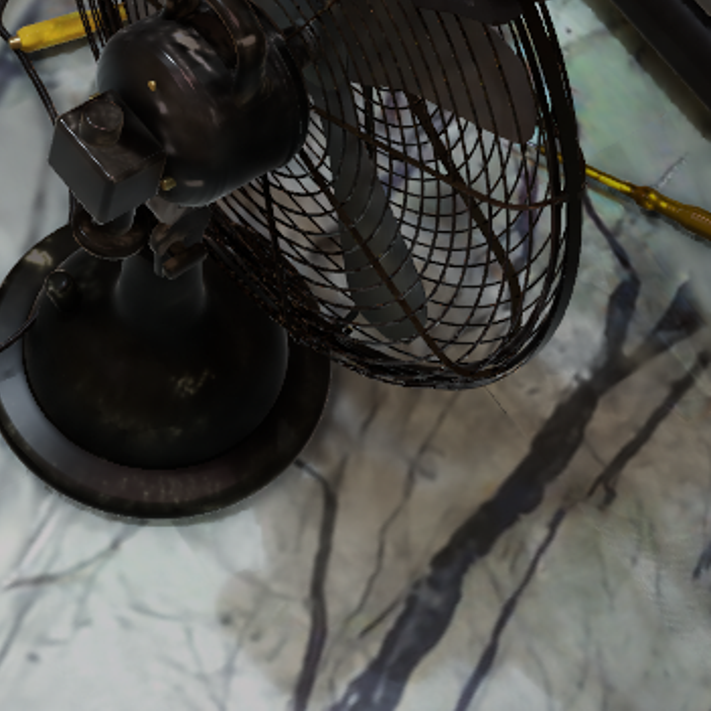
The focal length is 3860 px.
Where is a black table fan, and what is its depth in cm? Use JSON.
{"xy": [148, 317], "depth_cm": 245.7}
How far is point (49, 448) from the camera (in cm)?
251.8
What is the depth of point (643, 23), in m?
2.609
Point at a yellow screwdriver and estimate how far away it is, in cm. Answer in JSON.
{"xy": [25, 39], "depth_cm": 267.1}
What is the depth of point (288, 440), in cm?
251.9
